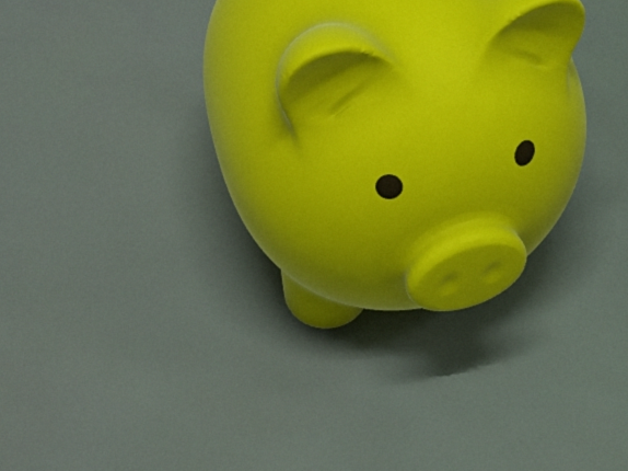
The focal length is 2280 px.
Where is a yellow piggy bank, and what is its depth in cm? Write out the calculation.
Pixel: (353, 56)
Endpoints: (207, 113), (585, 109)
Apparent span = √((585 − 207)² + (113 − 109)²) = 378 px
Real span ≈ 9.2 cm
Distance from the camera = focal length × real span / apparent span = 2280 × 9.2 / 378 = 55.5 cm
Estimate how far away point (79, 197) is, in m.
0.607
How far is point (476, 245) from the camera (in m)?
0.534
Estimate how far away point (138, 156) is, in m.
0.618
